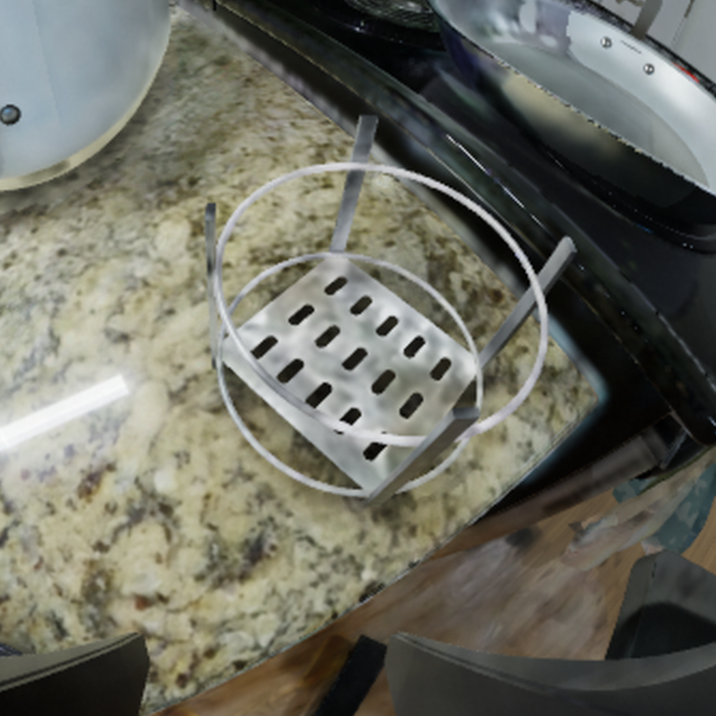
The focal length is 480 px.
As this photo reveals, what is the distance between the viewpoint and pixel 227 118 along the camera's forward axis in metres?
0.318

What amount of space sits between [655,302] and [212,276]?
0.753ft

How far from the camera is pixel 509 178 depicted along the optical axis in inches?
9.72

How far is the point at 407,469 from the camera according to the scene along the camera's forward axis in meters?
0.151

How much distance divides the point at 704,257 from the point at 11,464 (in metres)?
0.425

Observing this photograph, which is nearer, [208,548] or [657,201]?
[208,548]

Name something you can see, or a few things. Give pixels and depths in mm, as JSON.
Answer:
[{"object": "pan", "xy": [635, 135], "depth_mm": 311}, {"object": "white toaster", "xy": [20, 60], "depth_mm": 169}]

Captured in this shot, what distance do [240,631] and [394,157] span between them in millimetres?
290

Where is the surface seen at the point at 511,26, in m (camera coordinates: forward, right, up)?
(0.366, 0.163, 0.306)

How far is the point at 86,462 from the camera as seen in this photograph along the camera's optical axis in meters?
0.178

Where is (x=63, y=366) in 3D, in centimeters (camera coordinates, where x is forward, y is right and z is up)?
(19.7, -13.9, -0.6)

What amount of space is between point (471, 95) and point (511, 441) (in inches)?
9.53

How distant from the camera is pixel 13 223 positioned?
231 millimetres

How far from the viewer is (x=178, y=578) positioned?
166mm

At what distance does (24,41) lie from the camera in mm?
163

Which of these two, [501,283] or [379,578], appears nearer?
[379,578]

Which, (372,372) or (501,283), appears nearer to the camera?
(372,372)

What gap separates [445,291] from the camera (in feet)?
0.882
